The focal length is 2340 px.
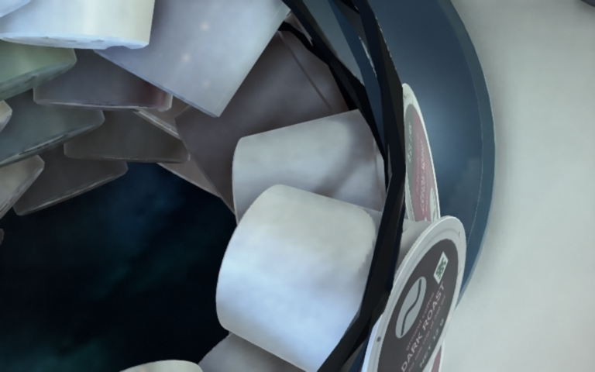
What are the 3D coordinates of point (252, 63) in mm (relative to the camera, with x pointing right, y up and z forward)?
(-11, 31, 589)

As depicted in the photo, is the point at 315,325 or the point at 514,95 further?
the point at 514,95

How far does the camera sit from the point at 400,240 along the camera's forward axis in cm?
52.5

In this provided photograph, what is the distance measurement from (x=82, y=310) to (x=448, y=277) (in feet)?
0.71

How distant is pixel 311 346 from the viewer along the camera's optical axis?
1.736 feet

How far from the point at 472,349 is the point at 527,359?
0.058 ft

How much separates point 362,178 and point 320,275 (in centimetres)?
4.2

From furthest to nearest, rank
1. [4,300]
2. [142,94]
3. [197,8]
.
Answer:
[4,300], [142,94], [197,8]

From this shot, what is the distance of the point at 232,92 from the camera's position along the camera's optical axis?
58.8cm

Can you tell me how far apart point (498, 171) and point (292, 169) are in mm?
204

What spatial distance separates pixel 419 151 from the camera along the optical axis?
0.58 m

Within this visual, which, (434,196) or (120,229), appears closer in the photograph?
(434,196)

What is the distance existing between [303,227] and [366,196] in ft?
0.10

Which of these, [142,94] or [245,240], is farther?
[142,94]

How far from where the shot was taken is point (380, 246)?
477mm

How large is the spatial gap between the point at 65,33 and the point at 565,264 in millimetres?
256

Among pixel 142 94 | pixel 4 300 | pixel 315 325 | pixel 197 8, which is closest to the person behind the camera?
pixel 315 325

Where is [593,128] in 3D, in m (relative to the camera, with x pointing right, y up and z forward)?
(0.096, 0.019, 0.761)

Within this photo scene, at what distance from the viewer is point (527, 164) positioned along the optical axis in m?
0.76

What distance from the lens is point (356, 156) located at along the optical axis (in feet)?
1.84

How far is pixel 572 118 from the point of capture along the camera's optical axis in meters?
0.76

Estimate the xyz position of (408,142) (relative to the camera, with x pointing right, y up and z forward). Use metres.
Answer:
(0.027, 0.010, 0.565)

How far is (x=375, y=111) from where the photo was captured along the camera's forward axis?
0.54m
